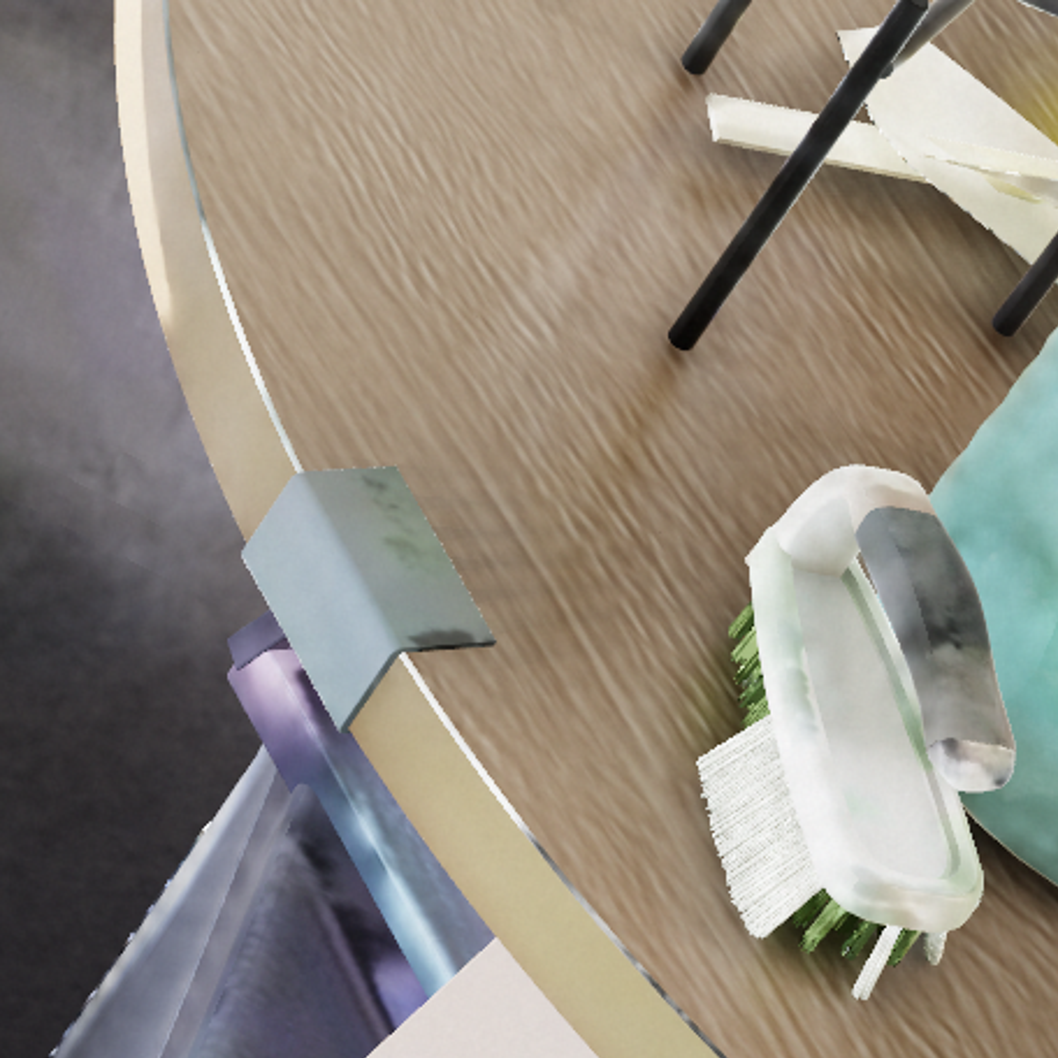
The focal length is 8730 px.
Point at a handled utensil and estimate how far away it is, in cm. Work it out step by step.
Location: (799, 780)
Endpoints: (811, 950), (921, 487)
Size in the image = sqrt((921 - 811)^2 + (950 - 487)^2) = 476 px
True size: about 10.2 cm
Depth = focal length * true size / size in the image = 8730 * 10.2 / 476 = 187.1 cm
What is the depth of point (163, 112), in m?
1.927
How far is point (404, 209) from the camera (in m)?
1.937
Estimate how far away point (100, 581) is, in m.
2.908
